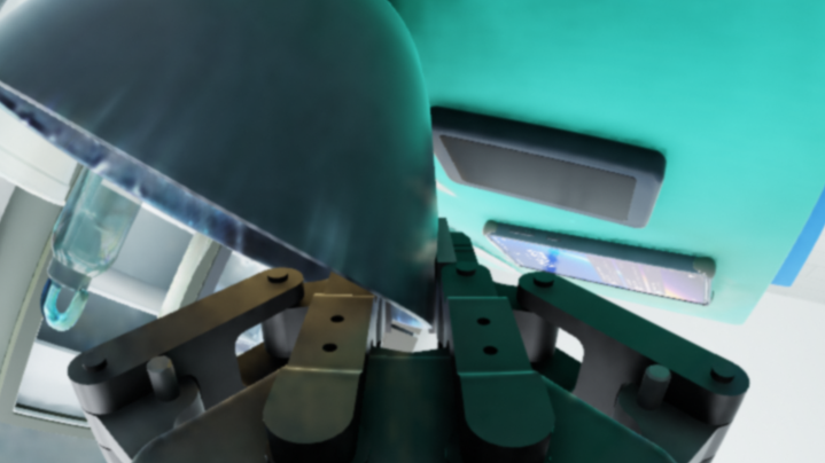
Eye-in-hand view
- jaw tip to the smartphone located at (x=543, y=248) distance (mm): 191
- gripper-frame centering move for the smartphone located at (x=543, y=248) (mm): right: 91, down: 67
